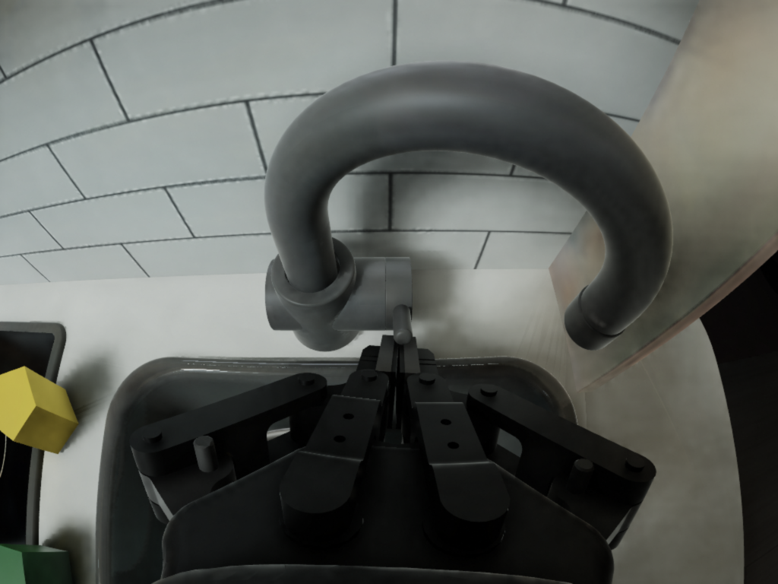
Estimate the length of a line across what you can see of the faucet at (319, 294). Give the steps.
Physical size ≈ 5.0 cm
Endpoints: (265, 294), (385, 294)
Size in pixels = 385 - 265 = 120 px
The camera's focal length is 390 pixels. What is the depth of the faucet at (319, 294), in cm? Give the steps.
Depth = focal length * physical size / size in pixels = 390 * 5.0 / 120 = 16.2 cm
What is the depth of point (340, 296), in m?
0.148
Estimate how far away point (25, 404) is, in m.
0.123
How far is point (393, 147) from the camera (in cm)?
7.6
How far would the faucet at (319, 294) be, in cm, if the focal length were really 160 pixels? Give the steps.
Depth = focal length * physical size / size in pixels = 160 * 5.0 / 120 = 6.7 cm
